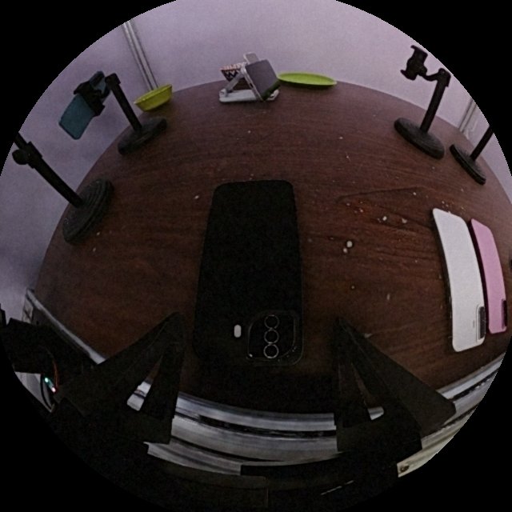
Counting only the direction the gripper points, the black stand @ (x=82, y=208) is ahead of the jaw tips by 107 mm.
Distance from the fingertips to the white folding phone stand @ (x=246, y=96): 377 mm.
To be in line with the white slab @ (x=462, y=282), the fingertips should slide 195 mm right.
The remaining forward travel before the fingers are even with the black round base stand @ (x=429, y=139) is 194 mm.
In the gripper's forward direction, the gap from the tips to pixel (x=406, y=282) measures 28 mm.
